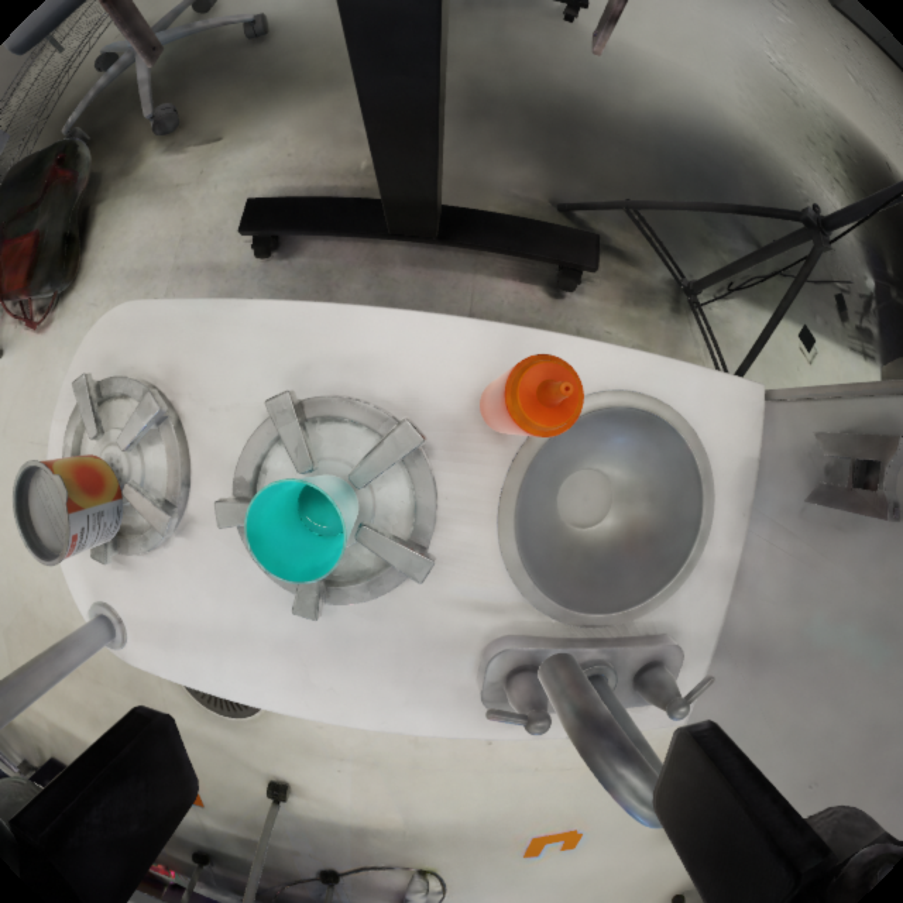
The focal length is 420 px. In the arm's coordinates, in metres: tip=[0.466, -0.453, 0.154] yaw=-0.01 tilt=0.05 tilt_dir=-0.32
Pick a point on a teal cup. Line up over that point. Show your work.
Teal cup: pixel (284, 511)
Going straight down, the gripper lands at: (425, 524)
Gap right in the image ≈ -0.077 m
Gap up in the image ≈ 0.013 m
Image right, in the arm's axes = (cos(yaw), sin(yaw)) = (cos(-0.01), sin(-0.01)) = (1.000, -0.010)
Image up, in the arm's axes = (-sin(yaw), cos(yaw)) = (0.010, 1.000)
Move = gap right × image right + gap up × image up = -0.077 × (1.000, -0.010) + 0.013 × (0.010, 1.000) = (-0.077, 0.014) m
Goal = tip + move = (0.466, -0.453) + (-0.077, 0.014) = (0.389, -0.439) m
Distance to move = √((-0.077)² + 0.014²) = 0.078 m
Lined up already (within 0.02 m)? 0.078 ≥ 0.02, so no
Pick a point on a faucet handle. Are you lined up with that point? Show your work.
Faucet handle: pixel (522, 699)
Going straight down, the gripper lands at: (425, 524)
Gap right in the image ≈ 0.057 m
Gap up in the image ≈ -0.105 m
Image right, in the arm's axes = (cos(yaw), sin(yaw)) = (cos(-0.01), sin(-0.01)) = (1.000, -0.010)
Image up, in the arm's axes = (-sin(yaw), cos(yaw)) = (0.010, 1.000)
Move = gap right × image right + gap up × image up = 0.057 × (1.000, -0.010) + (-0.105) × (0.010, 1.000) = (0.056, -0.106) m
Goal = tip + move = (0.466, -0.453) + (0.056, -0.106) = (0.522, -0.559) m
Distance to move = √(0.056² + (-0.106)²) = 0.120 m
Lined up (within 0.02 m)? 0.120 ≥ 0.02, so no
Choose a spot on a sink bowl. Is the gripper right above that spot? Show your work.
Sink bowl: pixel (582, 494)
Going straight down, the gripper lands at: (425, 524)
Gap right in the image ≈ 0.124 m
Gap up in the image ≈ 0.004 m
Image right, in the arm's axes = (cos(yaw), sin(yaw)) = (cos(-0.01), sin(-0.01)) = (1.000, -0.010)
Image up, in the arm's axes = (-sin(yaw), cos(yaw)) = (0.010, 1.000)
Move = gap right × image right + gap up × image up = 0.124 × (1.000, -0.010) + 0.004 × (0.010, 1.000) = (0.124, 0.003) m
Goal = tip + move = (0.466, -0.453) + (0.124, 0.003) = (0.590, -0.450) m
Distance to move = √(0.124² + 0.003²) = 0.124 m
Lined up (within 0.02 m)? 0.124 ≥ 0.02, so no
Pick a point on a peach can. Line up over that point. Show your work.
Peach can: pixel (96, 481)
Going straight down, the gripper lands at: (425, 524)
Gap right in the image ≈ -0.211 m
Gap up in the image ≈ 0.028 m
Image right, in the arm's axes = (cos(yaw), sin(yaw)) = (cos(-0.01), sin(-0.01)) = (1.000, -0.010)
Image up, in the arm's axes = (-sin(yaw), cos(yaw)) = (0.010, 1.000)
Move = gap right × image right + gap up × image up = -0.211 × (1.000, -0.010) + 0.028 × (0.010, 1.000) = (-0.211, 0.030) m
Goal = tip + move = (0.466, -0.453) + (-0.211, 0.030) = (0.255, -0.423) m
Distance to move = √((-0.211)² + 0.030²) = 0.213 m
Lined up already (within 0.02 m)? 0.213 ≥ 0.02, so no
